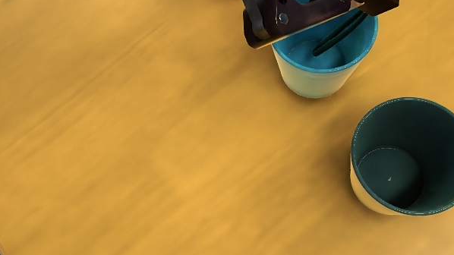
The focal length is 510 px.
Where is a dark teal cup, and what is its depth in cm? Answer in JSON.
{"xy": [424, 145], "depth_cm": 37.6}
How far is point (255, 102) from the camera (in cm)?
43.6
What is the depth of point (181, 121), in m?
0.438
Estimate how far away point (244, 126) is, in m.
0.430
